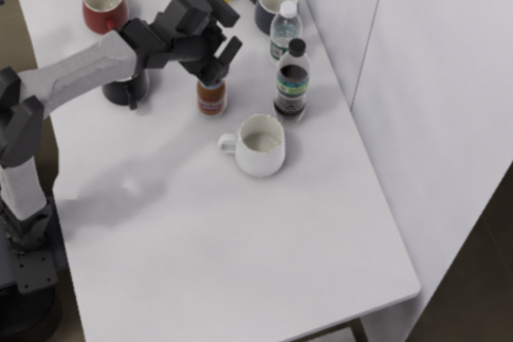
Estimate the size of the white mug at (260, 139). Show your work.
Physical size ≈ 11.3 cm
Edges: (239, 165), (277, 120)
Apparent size = √((277 - 239)² + (165 - 120)²) = 59 px
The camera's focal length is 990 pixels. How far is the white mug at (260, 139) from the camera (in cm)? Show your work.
Depth = focal length × physical size / apparent size = 990 × 11.3 / 59 = 189.6 cm
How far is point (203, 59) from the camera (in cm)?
169.9
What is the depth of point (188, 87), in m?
1.955
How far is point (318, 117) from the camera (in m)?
1.932
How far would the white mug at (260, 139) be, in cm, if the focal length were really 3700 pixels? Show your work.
Depth = focal length × physical size / apparent size = 3700 × 11.3 / 59 = 708.6 cm
